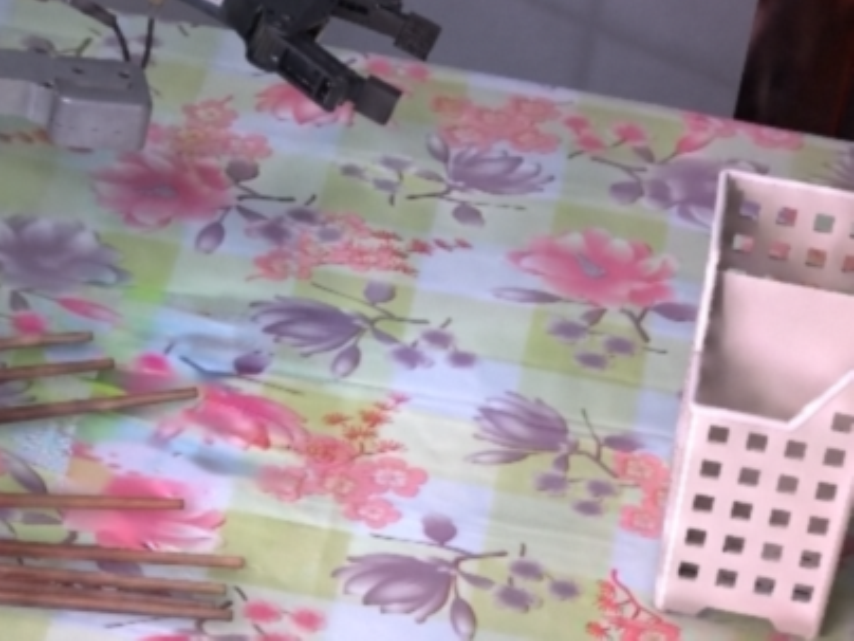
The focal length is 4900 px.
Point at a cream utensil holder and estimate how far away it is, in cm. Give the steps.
Position in the image: (778, 432)
Endpoints: (739, 613), (812, 184)
Span in the image = sqrt((812 - 739)^2 + (613 - 184)^2) = 435 px
Real span ≈ 20.8 cm
Depth = focal length * real span / span in the image = 4900 * 20.8 / 435 = 234.3 cm
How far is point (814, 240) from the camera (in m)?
2.288
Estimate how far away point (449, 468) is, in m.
2.314
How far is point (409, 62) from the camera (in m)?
2.674
